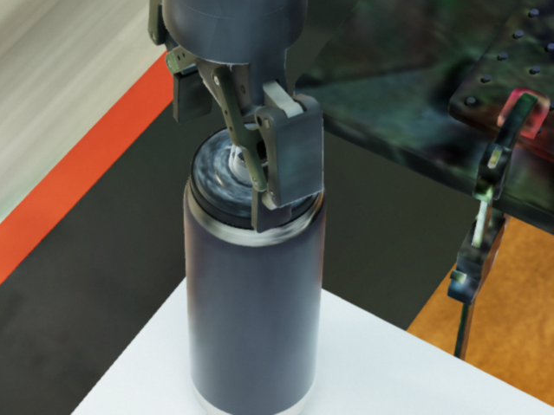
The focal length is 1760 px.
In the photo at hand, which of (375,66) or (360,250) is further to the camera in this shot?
(360,250)

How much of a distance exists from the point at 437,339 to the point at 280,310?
3.468 ft

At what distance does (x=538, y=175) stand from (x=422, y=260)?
1.001 metres

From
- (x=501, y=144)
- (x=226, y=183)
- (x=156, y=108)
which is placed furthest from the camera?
(x=156, y=108)

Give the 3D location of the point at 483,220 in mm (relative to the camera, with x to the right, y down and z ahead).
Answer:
(138, 9, 1180)

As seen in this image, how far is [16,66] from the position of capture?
238.3cm

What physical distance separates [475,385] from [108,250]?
1047 millimetres

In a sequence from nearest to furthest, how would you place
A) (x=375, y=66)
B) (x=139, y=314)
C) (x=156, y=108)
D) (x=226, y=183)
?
1. (x=226, y=183)
2. (x=375, y=66)
3. (x=139, y=314)
4. (x=156, y=108)

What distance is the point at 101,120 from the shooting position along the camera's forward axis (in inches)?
91.32

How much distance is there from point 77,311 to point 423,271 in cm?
42.7

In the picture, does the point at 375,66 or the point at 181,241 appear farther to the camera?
the point at 181,241

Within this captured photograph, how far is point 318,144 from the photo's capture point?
0.895 m

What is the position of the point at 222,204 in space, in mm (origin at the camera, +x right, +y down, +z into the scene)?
(-31, -2, 1011)

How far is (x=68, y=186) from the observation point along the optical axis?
224.5cm

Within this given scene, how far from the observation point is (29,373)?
2.072m

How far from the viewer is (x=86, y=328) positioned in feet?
6.934

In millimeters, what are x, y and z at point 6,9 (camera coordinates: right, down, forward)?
(-377, -275, 2449)

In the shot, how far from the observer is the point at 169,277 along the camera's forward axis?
2.162 metres

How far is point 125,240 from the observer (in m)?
2.198

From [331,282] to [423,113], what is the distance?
0.955 meters

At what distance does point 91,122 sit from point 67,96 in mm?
58

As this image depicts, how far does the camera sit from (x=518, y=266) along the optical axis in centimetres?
217.6

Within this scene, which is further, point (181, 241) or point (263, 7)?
point (181, 241)
